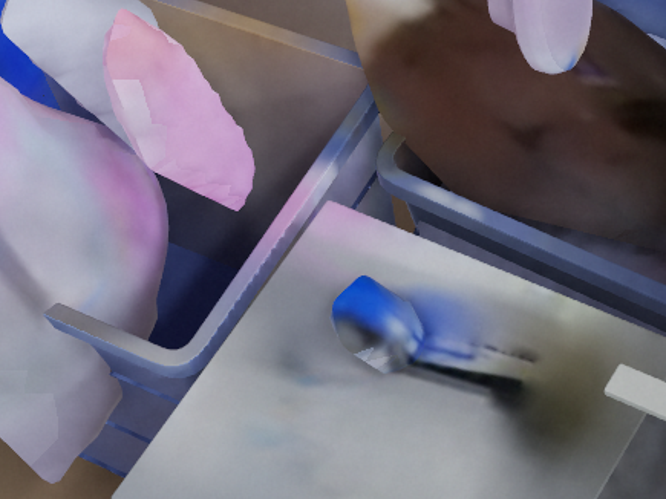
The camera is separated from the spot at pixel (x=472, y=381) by 1.66 m.
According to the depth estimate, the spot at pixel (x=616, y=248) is 1.83 m from the camera.
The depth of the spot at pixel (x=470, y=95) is 1.86 m.
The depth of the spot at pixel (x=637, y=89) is 1.86 m.
